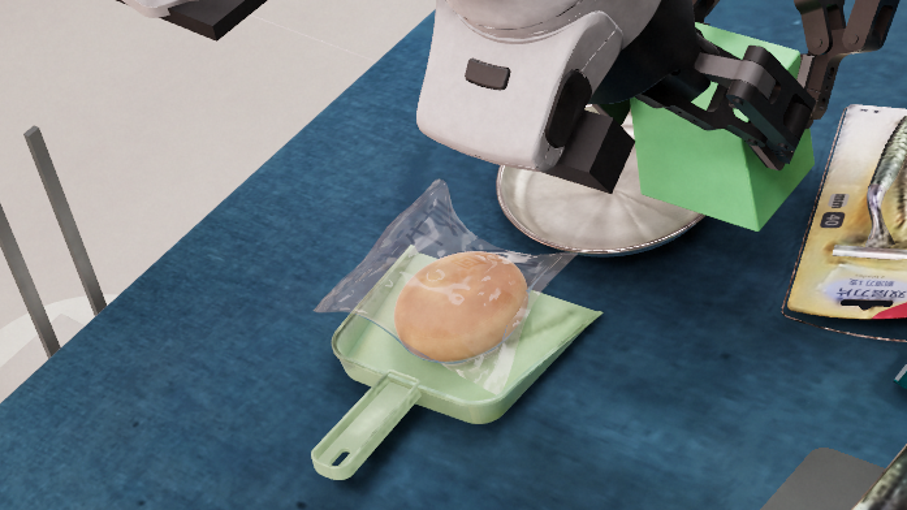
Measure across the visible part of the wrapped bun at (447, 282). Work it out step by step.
Physical size ≈ 10.0 cm
Edge pixels: (374, 243), (524, 324)
Size in the image = √((524 − 374)² + (324 − 243)²) = 170 px
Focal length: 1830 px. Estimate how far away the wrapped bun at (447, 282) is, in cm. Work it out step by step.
Depth = focal length × physical size / size in the image = 1830 × 10.0 / 170 = 107.6 cm
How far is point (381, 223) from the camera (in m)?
1.12
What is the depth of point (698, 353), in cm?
100.7
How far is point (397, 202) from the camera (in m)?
1.13
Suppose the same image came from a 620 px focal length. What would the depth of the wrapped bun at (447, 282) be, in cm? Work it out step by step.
Depth = focal length × physical size / size in the image = 620 × 10.0 / 170 = 36.5 cm
